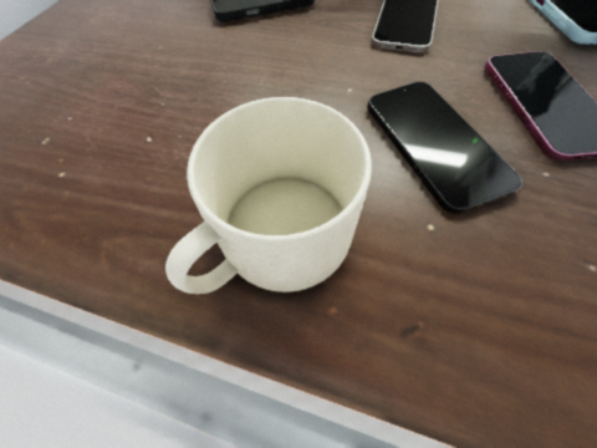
Between the light blue phone case at (581, 34) and the cream mug at (253, 179), the nearer to the camera turns out to be the cream mug.
Judging by eye, the black phone at (476, 167) is 208 mm from the camera.
Comparing the pink-framed phone at (564, 103) with the point at (246, 19), the nearer to the camera is the pink-framed phone at (564, 103).
Seen from the camera, the point at (411, 188) lies at a depth of 210 mm.
The camera is separated from the point at (131, 123) by 245 mm.
The point at (289, 108) sits 138 mm from the camera.
Weighing the point at (534, 125) against the point at (236, 357) for camera distance, the nearer is the point at (236, 357).
A string stretched from the light blue phone case at (581, 34) to the black phone at (476, 167) would measure 271 mm.
